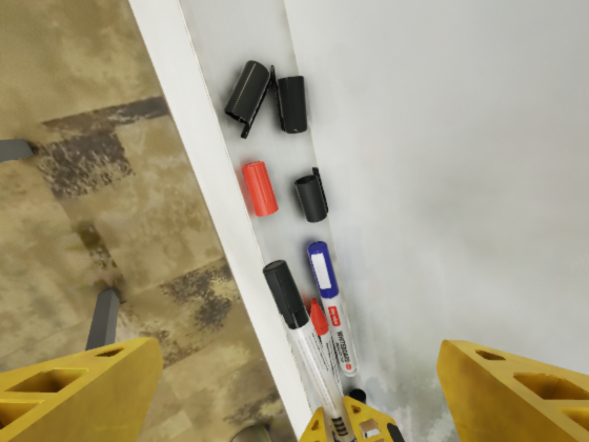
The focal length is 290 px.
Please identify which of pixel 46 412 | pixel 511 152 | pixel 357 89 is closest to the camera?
pixel 46 412

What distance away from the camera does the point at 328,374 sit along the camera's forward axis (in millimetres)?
187

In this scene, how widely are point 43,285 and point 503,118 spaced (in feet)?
3.65

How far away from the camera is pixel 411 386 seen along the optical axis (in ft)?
0.68

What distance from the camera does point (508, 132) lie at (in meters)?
0.09

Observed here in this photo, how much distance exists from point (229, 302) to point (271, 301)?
58.0 cm

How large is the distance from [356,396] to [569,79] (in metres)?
0.30

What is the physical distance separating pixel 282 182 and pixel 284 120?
1.61 inches

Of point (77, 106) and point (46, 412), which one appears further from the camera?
point (77, 106)

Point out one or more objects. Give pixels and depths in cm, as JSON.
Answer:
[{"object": "whiteboard marker", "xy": [320, 382], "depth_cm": 18.5}, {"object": "red cap", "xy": [261, 192], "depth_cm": 18.3}, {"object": "black cap", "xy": [242, 106], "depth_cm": 16.4}]

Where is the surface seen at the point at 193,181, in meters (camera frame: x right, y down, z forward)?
(-0.329, -0.126, 0.964)

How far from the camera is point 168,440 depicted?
116.6 cm

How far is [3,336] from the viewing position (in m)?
0.83

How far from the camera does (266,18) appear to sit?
0.17 meters

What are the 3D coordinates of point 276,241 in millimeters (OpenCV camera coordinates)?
(-13, 15, 214)

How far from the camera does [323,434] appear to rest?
0.18m

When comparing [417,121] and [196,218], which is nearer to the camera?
[417,121]

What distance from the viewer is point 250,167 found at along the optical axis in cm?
17.7
